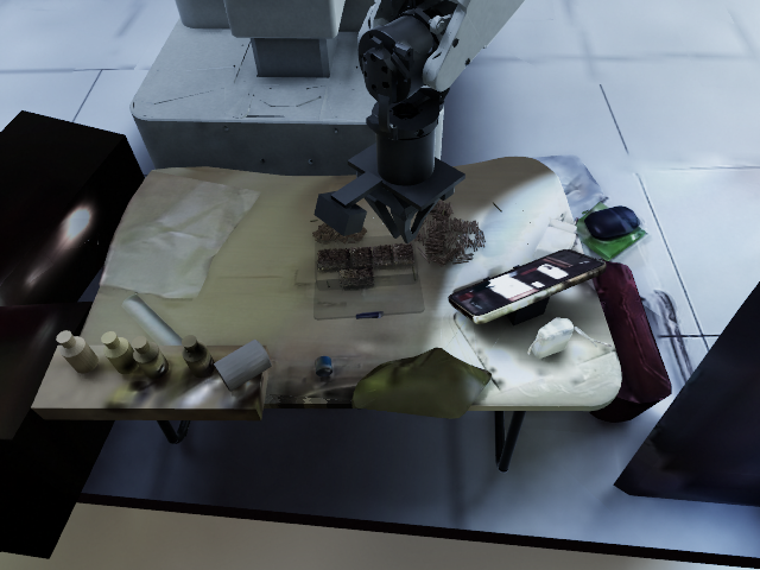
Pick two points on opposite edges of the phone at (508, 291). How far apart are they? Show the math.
Physical size ≈ 16.1 cm
Edges: (459, 312), (593, 257)
Size in pixels = √((593 − 459)² + (312 − 257)²) = 145 px
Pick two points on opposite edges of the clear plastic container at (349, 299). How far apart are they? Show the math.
Physical size ≈ 11.7 cm
Edges: (316, 281), (417, 274)
Size in pixels = √((417 − 316)² + (281 − 274)²) = 101 px
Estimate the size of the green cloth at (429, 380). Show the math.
Physical size ≈ 12.0 cm
Edges: (367, 374), (484, 387)
Size in pixels = √((484 − 367)² + (387 − 374)²) = 118 px
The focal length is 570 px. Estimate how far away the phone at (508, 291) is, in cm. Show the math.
Distance from the camera = focal length × physical size ÷ size in pixels = 570 × 16.1 ÷ 145 = 63.3 cm
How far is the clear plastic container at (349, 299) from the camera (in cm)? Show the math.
Distance from the camera = focal length × physical size ÷ size in pixels = 570 × 11.7 ÷ 101 = 66.0 cm
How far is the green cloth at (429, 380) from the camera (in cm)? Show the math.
Distance from the camera = focal length × physical size ÷ size in pixels = 570 × 12.0 ÷ 118 = 58.0 cm
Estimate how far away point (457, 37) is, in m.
0.45
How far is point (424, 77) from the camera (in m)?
0.47
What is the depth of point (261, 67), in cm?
94.1
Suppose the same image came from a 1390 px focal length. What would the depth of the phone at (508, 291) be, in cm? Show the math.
Distance from the camera = focal length × physical size ÷ size in pixels = 1390 × 16.1 ÷ 145 = 154.3 cm
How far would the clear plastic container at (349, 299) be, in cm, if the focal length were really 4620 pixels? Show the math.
Distance from the camera = focal length × physical size ÷ size in pixels = 4620 × 11.7 ÷ 101 = 535.2 cm
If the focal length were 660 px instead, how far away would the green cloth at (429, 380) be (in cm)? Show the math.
Distance from the camera = focal length × physical size ÷ size in pixels = 660 × 12.0 ÷ 118 = 67.1 cm
